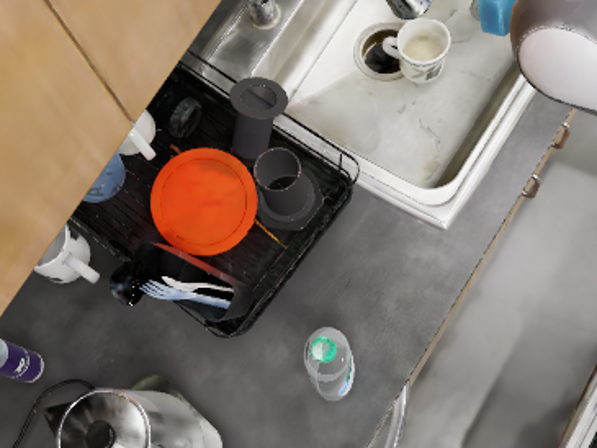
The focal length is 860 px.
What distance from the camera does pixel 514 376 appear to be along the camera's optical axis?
2.058 m

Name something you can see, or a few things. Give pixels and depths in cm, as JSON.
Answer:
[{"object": "dark grey flanged cylinder", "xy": [254, 143], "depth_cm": 123.4}, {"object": "dark grey hollow cylinder", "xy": [300, 208], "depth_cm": 123.7}, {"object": "black cap", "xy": [184, 123], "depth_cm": 127.8}, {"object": "orange plate", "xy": [221, 198], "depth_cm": 124.8}]

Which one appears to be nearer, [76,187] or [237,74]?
[76,187]

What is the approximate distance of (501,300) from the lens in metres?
2.113

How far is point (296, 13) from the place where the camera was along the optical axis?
142.8 centimetres

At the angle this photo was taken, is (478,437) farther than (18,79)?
Yes

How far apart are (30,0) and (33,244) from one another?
10.02 inches

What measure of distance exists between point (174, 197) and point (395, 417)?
46.0cm

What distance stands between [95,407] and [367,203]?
1.694 ft

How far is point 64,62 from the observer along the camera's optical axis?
669 mm

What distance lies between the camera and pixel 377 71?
62.10 inches

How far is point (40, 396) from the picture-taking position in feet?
4.117

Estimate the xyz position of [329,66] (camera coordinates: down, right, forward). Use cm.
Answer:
(-27.8, 5.4, 152.6)

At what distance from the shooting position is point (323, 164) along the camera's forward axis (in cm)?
128.4

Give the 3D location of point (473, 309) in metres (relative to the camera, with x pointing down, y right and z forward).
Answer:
(0.205, 0.416, 2.113)

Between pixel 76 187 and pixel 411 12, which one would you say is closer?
pixel 76 187

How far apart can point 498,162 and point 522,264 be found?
880 mm

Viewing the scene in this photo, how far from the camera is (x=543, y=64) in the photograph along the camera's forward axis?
1.939 ft
